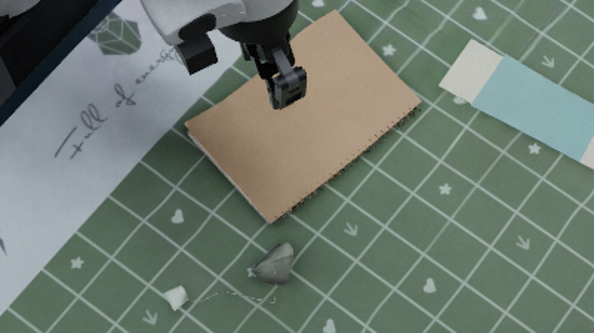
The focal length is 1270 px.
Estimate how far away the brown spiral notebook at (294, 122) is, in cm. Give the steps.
True size ≈ 20.7 cm
Edges: (226, 178), (378, 56)
Size in pixels = √((378 − 226)² + (178 − 56)²) = 195 px
Depth = focal length × true size / size in pixels = 1270 × 20.7 / 195 = 134.8 cm
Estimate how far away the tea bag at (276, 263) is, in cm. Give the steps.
True size ≈ 3.1 cm
Edges: (266, 253), (288, 275)
Size in pixels = √((288 − 266)² + (275 − 253)²) = 31 px
Depth = focal length × true size / size in pixels = 1270 × 3.1 / 31 = 127.0 cm
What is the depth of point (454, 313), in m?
1.228
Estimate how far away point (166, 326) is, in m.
1.215
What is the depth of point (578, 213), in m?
1.279
